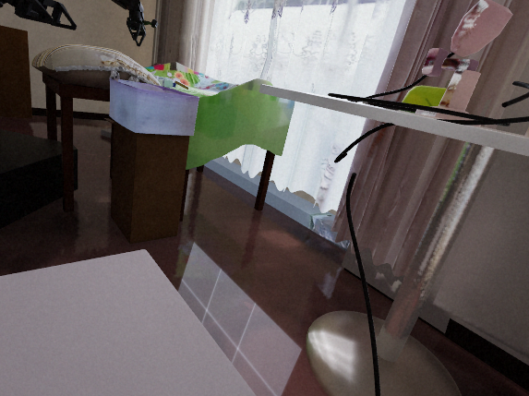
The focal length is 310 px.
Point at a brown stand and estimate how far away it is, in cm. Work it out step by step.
Position in the image: (137, 177)
Endpoints: (132, 243), (146, 133)
Size in pixels = √((146 − 132)² + (243 − 133)²) = 111 px
True size ≈ 45.2 cm
Depth = focal length × true size / size in pixels = 310 × 45.2 / 111 = 126.2 cm
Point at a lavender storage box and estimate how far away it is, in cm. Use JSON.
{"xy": [143, 105], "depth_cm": 105.7}
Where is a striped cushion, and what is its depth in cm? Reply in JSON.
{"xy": [100, 72], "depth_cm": 120.1}
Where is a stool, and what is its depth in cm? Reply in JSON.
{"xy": [66, 97], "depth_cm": 122.8}
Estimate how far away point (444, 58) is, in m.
0.549
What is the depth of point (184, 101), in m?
1.134
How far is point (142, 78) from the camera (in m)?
1.327
